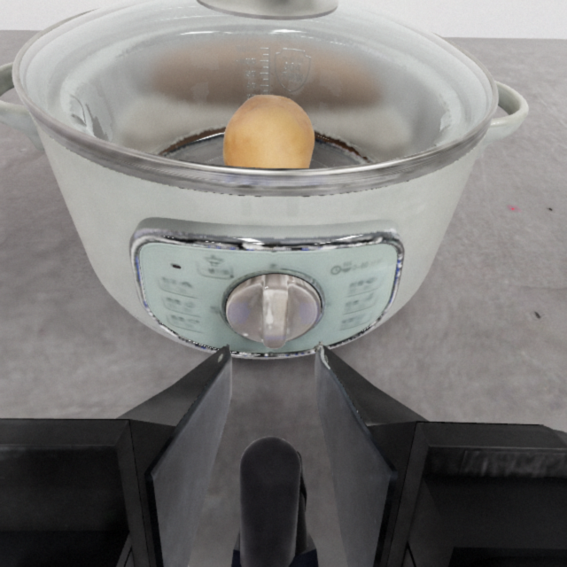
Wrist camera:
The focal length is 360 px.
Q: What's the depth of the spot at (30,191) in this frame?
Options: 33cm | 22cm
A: 33cm
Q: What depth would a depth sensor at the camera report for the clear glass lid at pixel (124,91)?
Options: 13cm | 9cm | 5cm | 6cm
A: 13cm
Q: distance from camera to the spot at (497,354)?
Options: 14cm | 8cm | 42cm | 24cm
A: 24cm
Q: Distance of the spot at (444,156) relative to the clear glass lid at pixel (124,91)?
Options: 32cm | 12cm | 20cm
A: 12cm
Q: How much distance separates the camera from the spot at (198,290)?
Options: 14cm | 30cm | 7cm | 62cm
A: 14cm
